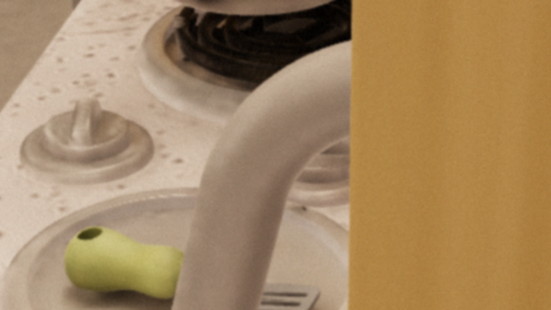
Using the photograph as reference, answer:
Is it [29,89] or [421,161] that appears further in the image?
[29,89]

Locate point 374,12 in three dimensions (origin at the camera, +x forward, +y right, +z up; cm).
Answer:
(13.2, 0.7, 1.0)

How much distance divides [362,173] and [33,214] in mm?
568

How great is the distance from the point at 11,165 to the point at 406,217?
604mm

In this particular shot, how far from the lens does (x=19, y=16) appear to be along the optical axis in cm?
239.5

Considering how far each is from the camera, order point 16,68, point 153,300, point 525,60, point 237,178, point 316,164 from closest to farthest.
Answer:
point 525,60
point 237,178
point 153,300
point 316,164
point 16,68

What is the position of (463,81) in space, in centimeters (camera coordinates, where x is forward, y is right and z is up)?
(13.3, 1.4, 0.5)

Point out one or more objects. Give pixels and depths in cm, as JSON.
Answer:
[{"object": "stove knob", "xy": [89, 137], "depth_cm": 72.0}, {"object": "green spatula", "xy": [92, 248], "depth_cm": 62.3}, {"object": "tap spout", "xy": [217, 257], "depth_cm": 38.2}]

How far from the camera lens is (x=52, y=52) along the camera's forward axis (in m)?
0.827

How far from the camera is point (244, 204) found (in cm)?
37.5

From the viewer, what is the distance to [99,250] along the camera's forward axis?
623 mm

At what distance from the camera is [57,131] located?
0.733m

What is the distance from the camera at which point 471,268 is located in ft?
0.460

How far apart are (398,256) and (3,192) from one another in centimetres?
58.3

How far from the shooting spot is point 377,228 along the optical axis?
140mm

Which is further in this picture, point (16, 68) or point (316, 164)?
point (16, 68)

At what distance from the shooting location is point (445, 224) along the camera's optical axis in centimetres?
13.9

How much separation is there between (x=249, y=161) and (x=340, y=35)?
16.93 inches
